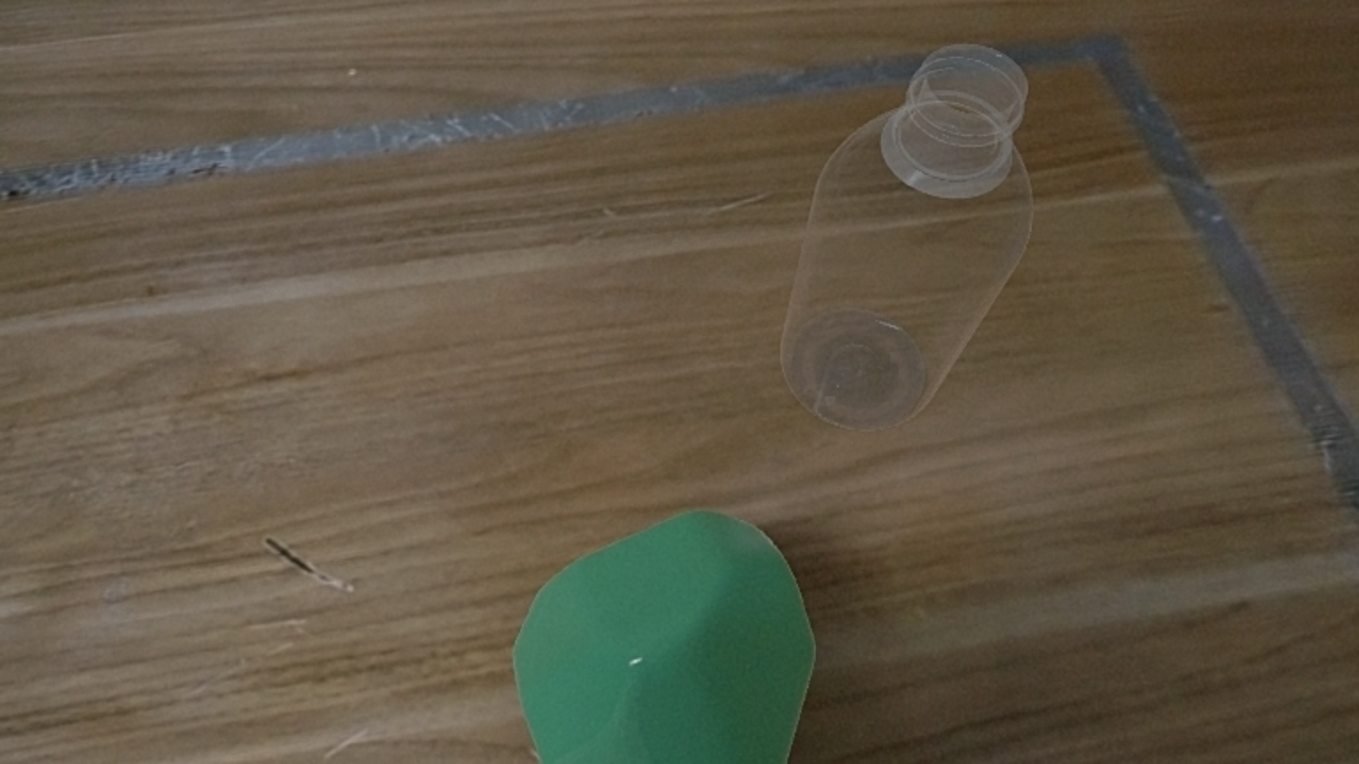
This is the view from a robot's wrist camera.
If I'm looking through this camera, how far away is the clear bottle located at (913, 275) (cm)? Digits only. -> 20.2
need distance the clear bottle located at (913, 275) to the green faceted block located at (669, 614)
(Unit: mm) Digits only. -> 104
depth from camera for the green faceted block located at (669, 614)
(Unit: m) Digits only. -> 0.174
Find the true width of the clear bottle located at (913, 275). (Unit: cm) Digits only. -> 5.8
